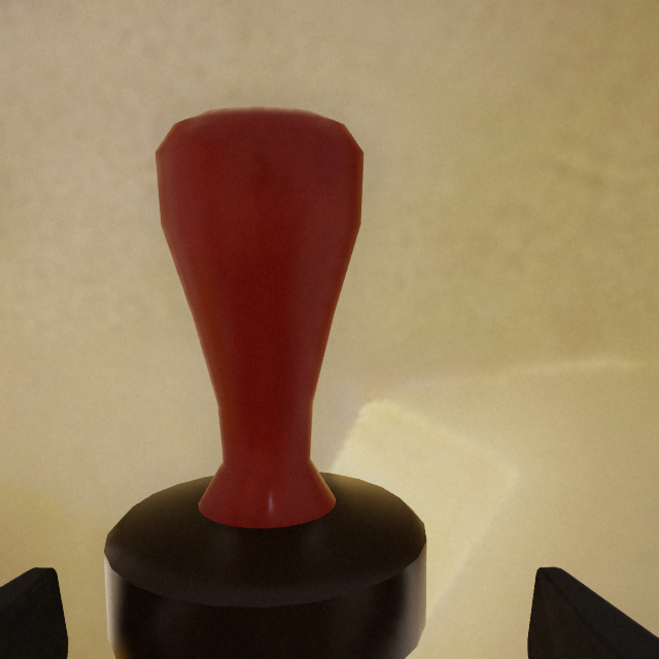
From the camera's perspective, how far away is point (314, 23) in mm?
107

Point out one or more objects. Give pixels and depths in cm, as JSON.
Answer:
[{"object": "red stamp", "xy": [195, 575], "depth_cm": 8.8}]

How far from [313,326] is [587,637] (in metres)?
0.046

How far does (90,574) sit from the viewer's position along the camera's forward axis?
5.38 inches

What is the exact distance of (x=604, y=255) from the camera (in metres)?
0.114

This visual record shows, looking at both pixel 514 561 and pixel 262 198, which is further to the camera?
pixel 514 561

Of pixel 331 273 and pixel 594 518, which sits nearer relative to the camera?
pixel 331 273

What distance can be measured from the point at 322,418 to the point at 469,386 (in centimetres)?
2.4

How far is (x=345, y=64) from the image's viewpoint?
0.355 feet

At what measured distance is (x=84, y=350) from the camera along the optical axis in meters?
0.124

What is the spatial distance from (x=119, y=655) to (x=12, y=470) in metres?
0.049

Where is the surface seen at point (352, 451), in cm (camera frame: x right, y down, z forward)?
(0.4, 2.0, 12.6)

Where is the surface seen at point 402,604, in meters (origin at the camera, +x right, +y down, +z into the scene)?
(0.009, 0.034, 0.094)

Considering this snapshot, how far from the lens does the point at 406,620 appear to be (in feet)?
0.312

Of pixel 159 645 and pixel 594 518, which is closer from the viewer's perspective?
pixel 159 645

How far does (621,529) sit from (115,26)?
112 mm

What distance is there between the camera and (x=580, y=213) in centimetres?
11.2

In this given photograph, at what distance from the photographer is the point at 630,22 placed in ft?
0.343
